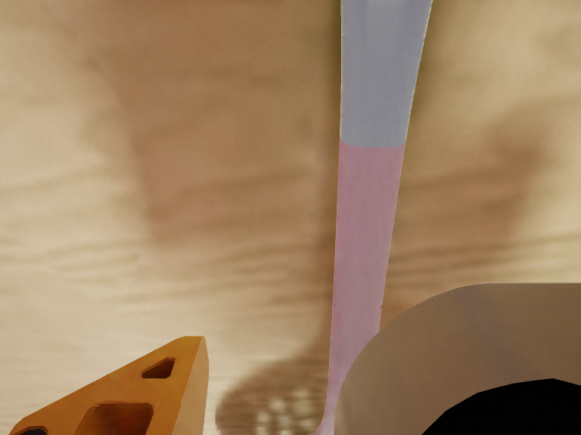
Is it the surface at <448, 392> or the surface at <345, 223> that's closer to the camera?
(a) the surface at <448, 392>
(b) the surface at <345, 223>
-> a
camera to the surface at <365, 20> distance pls
(a) 360 mm
(b) 207 mm
(c) 119 mm
-> c
Where along the depth axis is the surface at <349, 101>, counting from the camera?
(a) 130 mm
(b) 83 mm
(c) 53 mm
-> a
